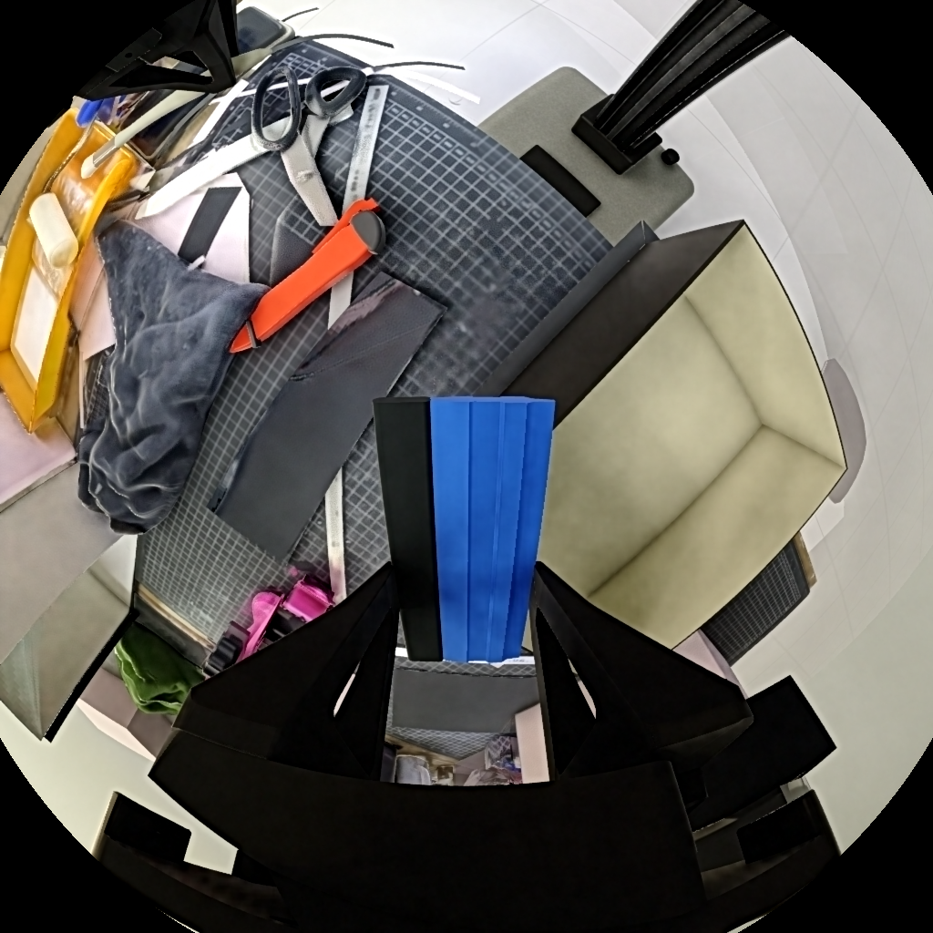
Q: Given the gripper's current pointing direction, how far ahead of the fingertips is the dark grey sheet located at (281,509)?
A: about 15.2 centimetres
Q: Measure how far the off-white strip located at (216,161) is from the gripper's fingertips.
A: about 32.6 centimetres
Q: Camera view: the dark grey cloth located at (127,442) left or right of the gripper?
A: left
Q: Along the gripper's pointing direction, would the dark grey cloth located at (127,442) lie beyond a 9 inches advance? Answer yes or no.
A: no
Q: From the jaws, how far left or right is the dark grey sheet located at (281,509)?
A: left by 15.1 centimetres
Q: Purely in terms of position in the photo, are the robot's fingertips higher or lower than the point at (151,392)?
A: lower
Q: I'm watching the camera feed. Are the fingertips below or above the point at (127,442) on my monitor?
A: below
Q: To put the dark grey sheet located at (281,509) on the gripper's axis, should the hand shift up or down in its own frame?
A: down
